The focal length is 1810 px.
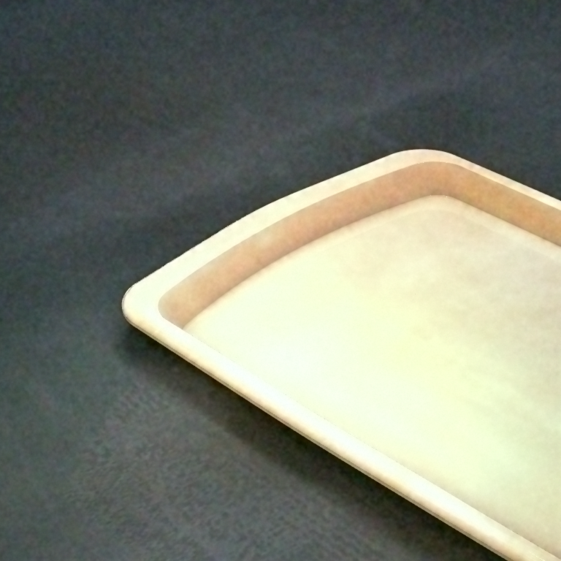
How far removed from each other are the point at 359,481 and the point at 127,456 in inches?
2.67

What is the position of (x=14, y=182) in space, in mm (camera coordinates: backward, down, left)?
(-657, -35, 97)

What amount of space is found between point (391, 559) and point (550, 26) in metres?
0.34

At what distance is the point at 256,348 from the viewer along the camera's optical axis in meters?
0.56

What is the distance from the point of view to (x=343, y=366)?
552 millimetres

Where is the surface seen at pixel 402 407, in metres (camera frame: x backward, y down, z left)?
(-0.534, 0.038, -0.036)

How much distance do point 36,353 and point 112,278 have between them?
0.154 feet

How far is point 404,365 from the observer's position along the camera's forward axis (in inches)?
21.70

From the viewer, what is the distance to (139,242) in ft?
2.04

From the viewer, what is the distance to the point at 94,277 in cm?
60.3

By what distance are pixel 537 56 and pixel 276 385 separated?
9.73 inches

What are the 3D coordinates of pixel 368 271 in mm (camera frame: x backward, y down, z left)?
(-596, -3, -29)

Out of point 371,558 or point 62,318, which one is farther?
point 62,318

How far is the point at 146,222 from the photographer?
632mm

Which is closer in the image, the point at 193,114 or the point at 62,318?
the point at 62,318

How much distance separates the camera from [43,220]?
25.00 inches

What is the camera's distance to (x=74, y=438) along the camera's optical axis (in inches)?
20.89

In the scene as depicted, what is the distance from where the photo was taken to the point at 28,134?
688mm

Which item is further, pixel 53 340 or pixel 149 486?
pixel 53 340

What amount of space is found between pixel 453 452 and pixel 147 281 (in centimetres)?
12.0

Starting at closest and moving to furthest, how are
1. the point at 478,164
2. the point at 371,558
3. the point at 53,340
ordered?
the point at 371,558 → the point at 53,340 → the point at 478,164

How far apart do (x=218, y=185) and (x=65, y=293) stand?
84 mm

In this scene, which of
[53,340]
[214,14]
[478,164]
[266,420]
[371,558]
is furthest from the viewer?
[214,14]
